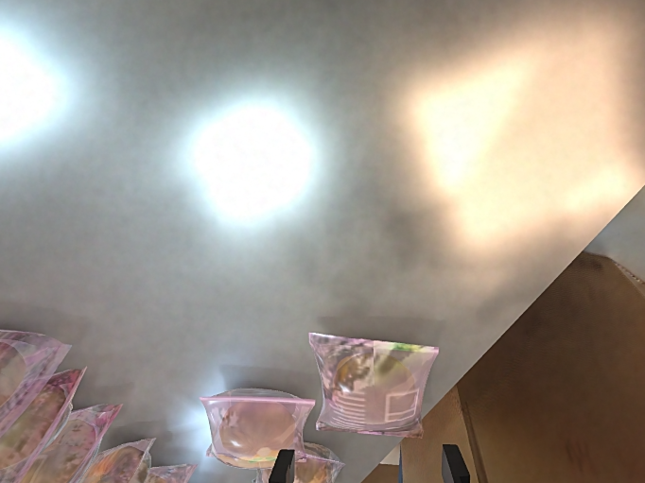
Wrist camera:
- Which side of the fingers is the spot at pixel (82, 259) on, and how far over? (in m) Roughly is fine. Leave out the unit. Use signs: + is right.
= -0.16
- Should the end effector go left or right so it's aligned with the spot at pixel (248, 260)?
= left
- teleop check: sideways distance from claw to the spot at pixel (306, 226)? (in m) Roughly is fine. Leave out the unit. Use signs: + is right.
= -0.03
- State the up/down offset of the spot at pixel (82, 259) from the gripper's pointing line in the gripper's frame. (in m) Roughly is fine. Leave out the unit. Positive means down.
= -0.09
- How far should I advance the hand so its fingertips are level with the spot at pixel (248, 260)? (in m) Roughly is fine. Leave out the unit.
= 0.03
